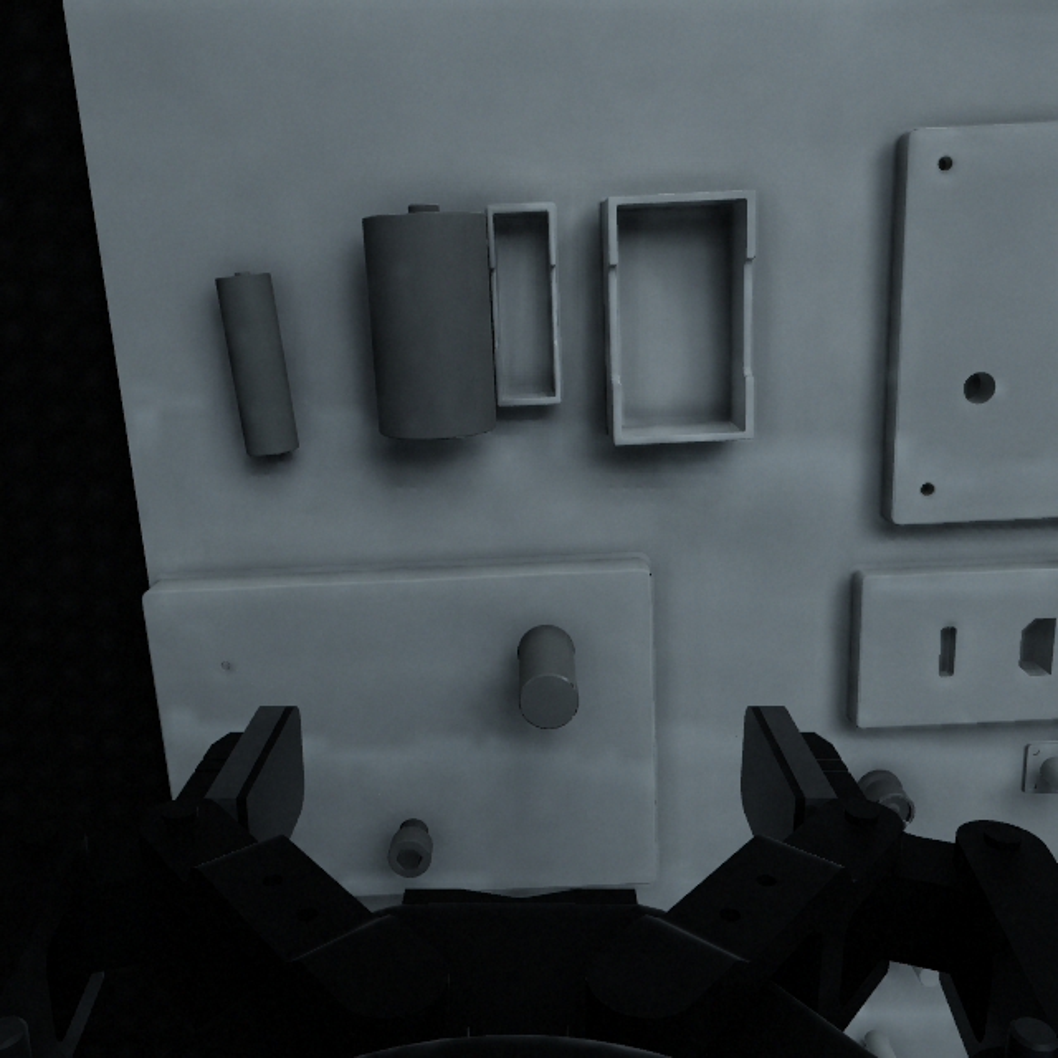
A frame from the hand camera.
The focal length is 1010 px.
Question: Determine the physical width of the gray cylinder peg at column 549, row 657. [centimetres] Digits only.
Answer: 1.6

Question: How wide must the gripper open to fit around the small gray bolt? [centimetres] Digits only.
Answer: 1.3

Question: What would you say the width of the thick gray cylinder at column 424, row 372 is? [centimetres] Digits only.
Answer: 3.2

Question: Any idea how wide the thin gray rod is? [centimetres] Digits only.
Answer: 1.5

